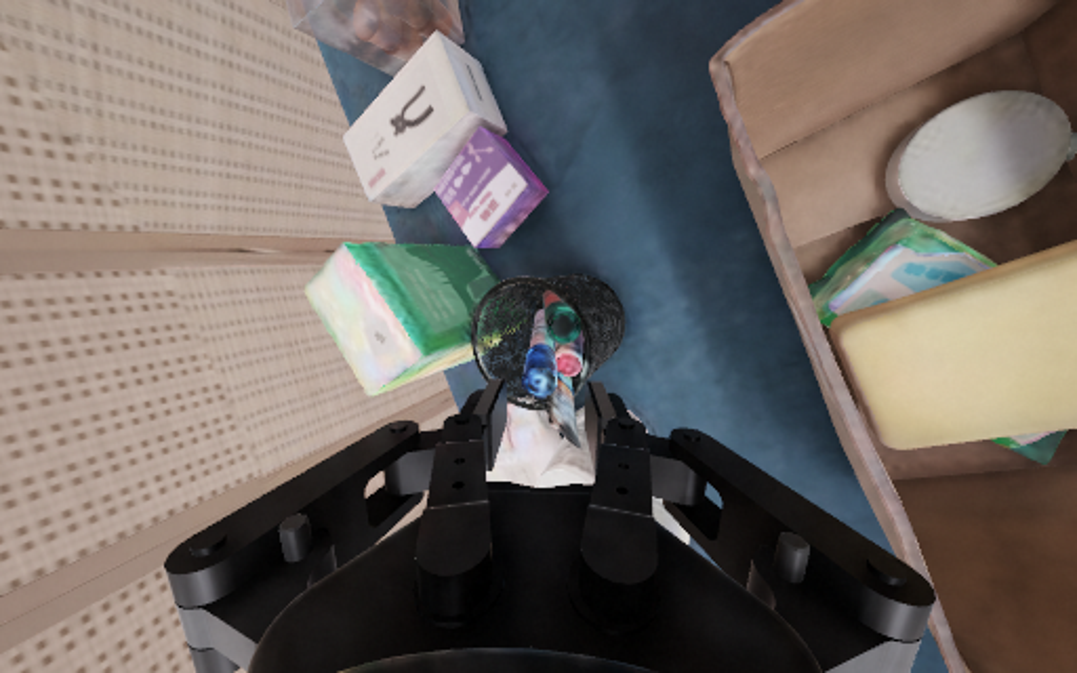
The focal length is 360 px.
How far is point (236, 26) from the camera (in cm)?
63.4
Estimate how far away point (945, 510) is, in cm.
19.2
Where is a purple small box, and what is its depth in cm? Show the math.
Location: (486, 184)
Opposite edges: (457, 222), (518, 155)
Apparent span = sqrt((518 - 457)^2 + (222 - 155)^2) = 91 px
True span ≈ 7.2 cm
Distance = focal length * true span / apparent span = 360 * 7.2 / 91 = 28.5 cm
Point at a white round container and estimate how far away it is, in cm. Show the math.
Location: (945, 184)
Opposite edges: (950, 107), (1006, 207)
Apparent span = sqrt((1006 - 950)^2 + (207 - 107)^2) = 115 px
True span ≈ 5.4 cm
Distance = focal length * true span / apparent span = 360 * 5.4 / 115 = 16.9 cm
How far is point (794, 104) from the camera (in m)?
0.157
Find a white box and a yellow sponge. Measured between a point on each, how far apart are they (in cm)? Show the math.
White box: pixel (423, 99), depth ≈ 27.4 cm
Yellow sponge: pixel (977, 381), depth ≈ 16.2 cm
Gap in the image plane ≈ 35.2 cm
Depth gap = 27.4 - 16.2 = 11.2 cm
Distance = sqrt(gap in the image plane^2 + depth gap^2) = sqrt(35.2^2 + 11.2^2) = 36.9 cm
